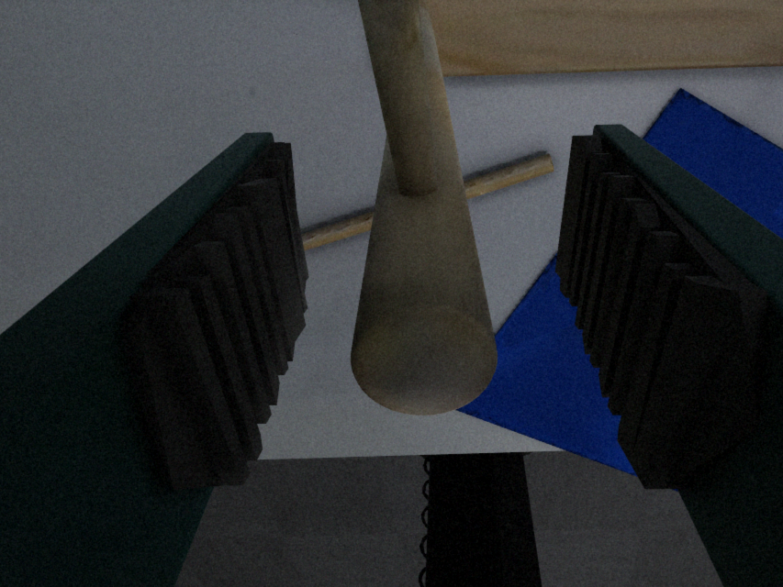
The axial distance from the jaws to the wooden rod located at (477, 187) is 0.333 m.
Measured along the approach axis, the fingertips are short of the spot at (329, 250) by 0.357 m.
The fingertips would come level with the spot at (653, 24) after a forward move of 0.328 m.
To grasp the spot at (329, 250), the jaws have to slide left.
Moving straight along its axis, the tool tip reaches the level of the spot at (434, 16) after 0.334 m.
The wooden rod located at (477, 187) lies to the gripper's right.
